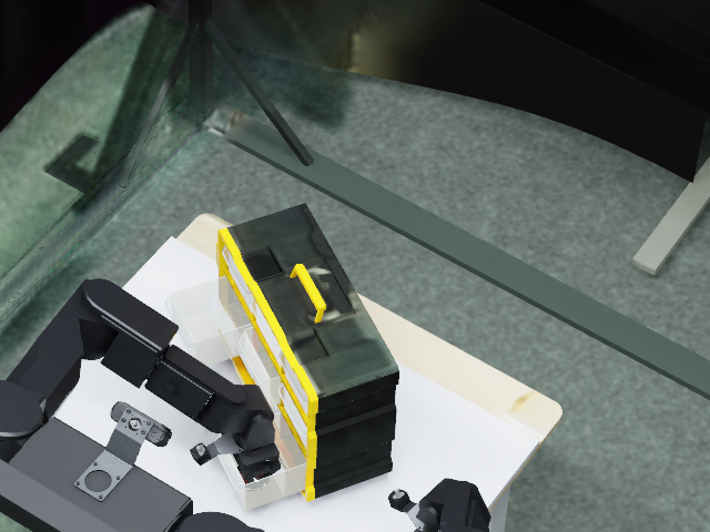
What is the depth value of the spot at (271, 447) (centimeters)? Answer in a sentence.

I'd estimate 449 centimetres.

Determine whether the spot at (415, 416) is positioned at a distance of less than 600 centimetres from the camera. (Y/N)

Y

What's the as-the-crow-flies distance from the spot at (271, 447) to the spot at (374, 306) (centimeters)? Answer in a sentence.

I get 50 centimetres.

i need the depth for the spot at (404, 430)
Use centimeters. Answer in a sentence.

That's 471 centimetres.

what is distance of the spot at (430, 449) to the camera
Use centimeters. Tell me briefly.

Maybe 469 centimetres.

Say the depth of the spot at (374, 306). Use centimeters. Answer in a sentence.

The camera is 490 centimetres from the spot at (374, 306).

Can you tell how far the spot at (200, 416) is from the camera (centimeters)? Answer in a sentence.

I'd estimate 441 centimetres.

